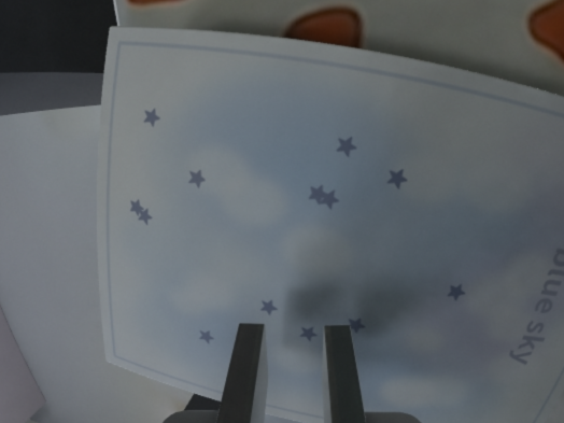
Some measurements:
Operator: How far off is the spot at pixel x=83, y=170 from whoever took this picture in centimeters? Round it. Say it as you would aloud.
Robot: One hundred centimetres.
Operator: How far off is the spot at pixel x=493, y=367 from whoever took this picture in centimeters? Round it. Say it as you would aloud.
Robot: Eleven centimetres.
Operator: How far off is the spot at pixel x=56, y=276 from whoever took this picture in centimeters? Round it. Say it as you would aloud.
Robot: One hundred thirteen centimetres.
Operator: How far off is the spot at pixel x=477, y=255 from whoever took this picture in centimeters? Round it. Say it as you would aloud.
Robot: Ten centimetres.
Operator: How far off is the spot at pixel x=104, y=107 from whoever took this picture in centimeters? Round it. Say it as you would aloud.
Robot: Eleven centimetres.
Operator: How far off is the spot at pixel x=457, y=227 from whoever took this picture in centimeters? Round it. Say it as you would aloud.
Robot: Ten centimetres.
Operator: does the spot at pixel x=95, y=211 sit further than 40 centimetres away from the lens
(yes/no)
Robot: Yes.
